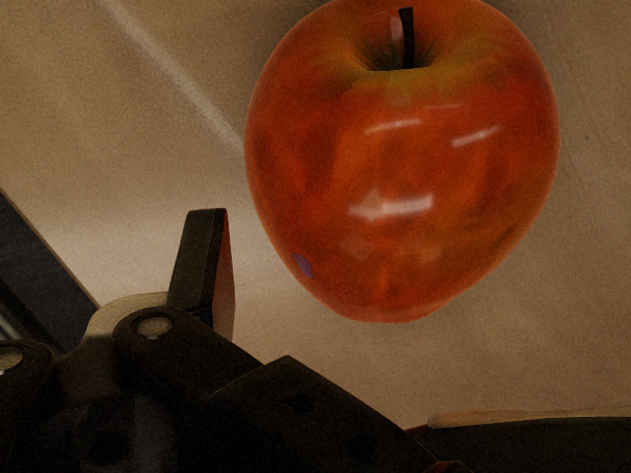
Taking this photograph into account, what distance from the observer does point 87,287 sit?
10.15 inches

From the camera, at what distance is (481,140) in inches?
6.33

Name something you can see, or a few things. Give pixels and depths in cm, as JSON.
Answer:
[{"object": "apple", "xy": [348, 108], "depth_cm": 16.3}]

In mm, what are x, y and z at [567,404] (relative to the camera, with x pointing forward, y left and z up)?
(291, -92, -62)

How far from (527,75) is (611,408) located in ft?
0.31

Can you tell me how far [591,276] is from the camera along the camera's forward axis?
0.872 feet

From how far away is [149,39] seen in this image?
0.22 metres

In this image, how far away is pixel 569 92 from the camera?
236 millimetres

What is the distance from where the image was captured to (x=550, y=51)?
230 mm

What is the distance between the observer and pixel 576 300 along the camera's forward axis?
0.885 ft

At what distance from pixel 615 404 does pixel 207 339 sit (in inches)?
1.99

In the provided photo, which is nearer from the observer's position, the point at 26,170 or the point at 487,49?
the point at 487,49

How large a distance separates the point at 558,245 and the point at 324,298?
98 millimetres

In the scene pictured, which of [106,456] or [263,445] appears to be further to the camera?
[106,456]

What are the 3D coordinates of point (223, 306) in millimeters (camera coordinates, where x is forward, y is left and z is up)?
(130, 15, -12)

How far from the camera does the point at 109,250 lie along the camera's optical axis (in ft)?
0.83

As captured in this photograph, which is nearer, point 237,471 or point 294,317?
point 237,471

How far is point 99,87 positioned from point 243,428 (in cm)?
16.8
